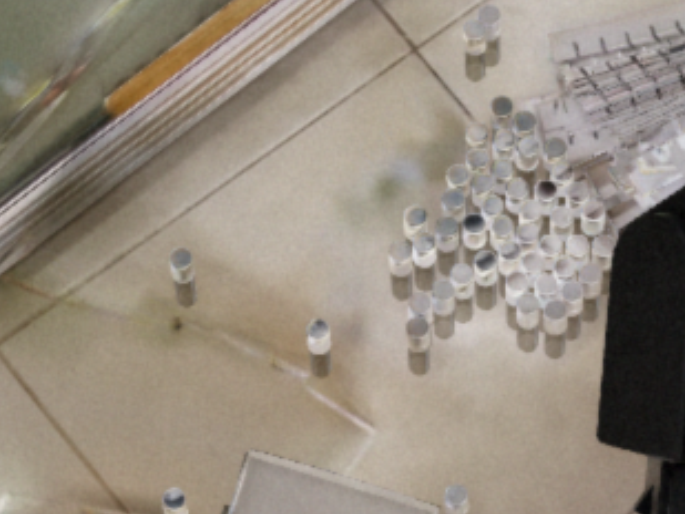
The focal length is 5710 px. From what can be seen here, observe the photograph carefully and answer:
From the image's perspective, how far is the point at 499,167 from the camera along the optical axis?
430.0cm

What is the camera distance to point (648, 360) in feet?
12.800

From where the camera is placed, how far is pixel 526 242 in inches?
168.38

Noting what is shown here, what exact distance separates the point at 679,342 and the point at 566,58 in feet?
1.887

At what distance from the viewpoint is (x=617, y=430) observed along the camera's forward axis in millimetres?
3926

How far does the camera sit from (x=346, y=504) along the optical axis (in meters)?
4.165

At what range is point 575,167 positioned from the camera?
172.10 inches

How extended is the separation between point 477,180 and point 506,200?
0.096 feet

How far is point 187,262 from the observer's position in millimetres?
4278

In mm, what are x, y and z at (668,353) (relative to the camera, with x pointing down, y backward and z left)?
(66, -3888, -222)

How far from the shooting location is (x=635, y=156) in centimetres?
433.6

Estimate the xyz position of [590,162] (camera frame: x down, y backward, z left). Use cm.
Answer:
(-7.2, -437.3, -19.0)

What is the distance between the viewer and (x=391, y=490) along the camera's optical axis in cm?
414.3

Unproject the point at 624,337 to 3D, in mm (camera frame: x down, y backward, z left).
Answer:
(55, -3916, -193)
